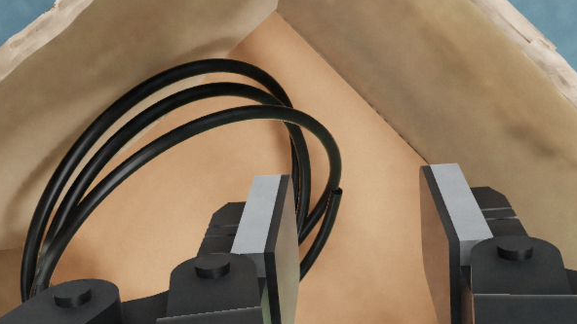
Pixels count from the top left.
Input: From the camera, how far is the spot at pixel (548, 162)?
Output: 7.1 in
Input: In the actual world, the spot at pixel (371, 48) is how far from the black coiled cable seen at (61, 221)?
Output: 3.5 in
Input: What is the depth value of the black coiled cable seen at (61, 221)?
Output: 8.3 in
Input: The spot at pixel (232, 148) closer than 4.9 in to the lens?
Output: no
Input: Compute the depth of the spot at pixel (160, 300) in camera coordinates.
Output: 4.9 in
Input: Estimate how far the spot at pixel (393, 80) lies from the spot at pixel (168, 167) in the physical scene.
Output: 3.8 in
Input: What is the depth value of the spot at pixel (393, 80)?
Output: 9.2 in
